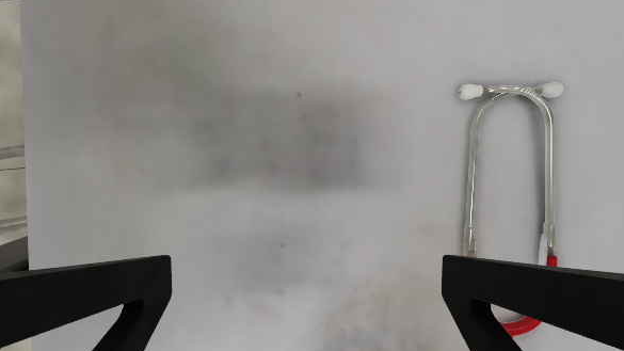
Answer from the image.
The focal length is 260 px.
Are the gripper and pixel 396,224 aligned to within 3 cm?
no
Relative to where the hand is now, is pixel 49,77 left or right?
left
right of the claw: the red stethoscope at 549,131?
yes
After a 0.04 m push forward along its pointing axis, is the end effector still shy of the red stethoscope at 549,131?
yes
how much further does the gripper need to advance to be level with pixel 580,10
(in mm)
113
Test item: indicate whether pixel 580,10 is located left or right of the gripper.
right
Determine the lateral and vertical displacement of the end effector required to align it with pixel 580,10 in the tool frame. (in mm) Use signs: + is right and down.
[202, -138]
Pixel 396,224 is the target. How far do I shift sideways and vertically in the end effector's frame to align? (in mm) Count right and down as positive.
[70, 23]
